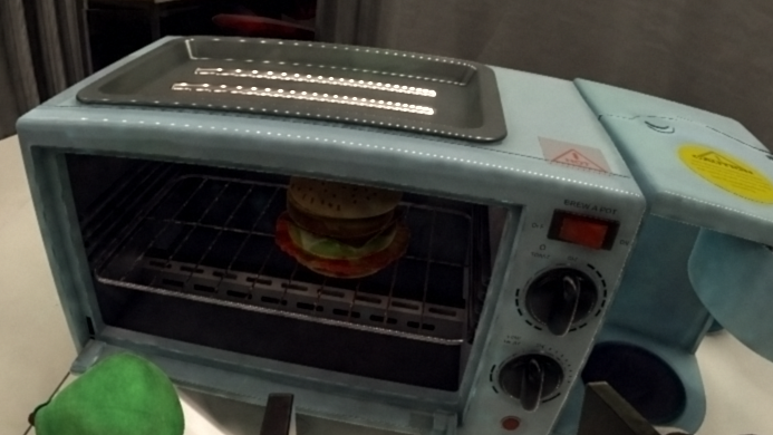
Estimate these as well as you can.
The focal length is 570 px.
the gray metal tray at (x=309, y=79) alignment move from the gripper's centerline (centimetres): 5 left and 12 up
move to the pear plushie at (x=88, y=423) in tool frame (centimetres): 15 left, 5 down and 7 forward
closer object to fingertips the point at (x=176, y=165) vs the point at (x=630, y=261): point at (x=630, y=261)
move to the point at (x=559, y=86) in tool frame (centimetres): 12 right, 12 up and 21 forward
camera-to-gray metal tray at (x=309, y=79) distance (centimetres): 34
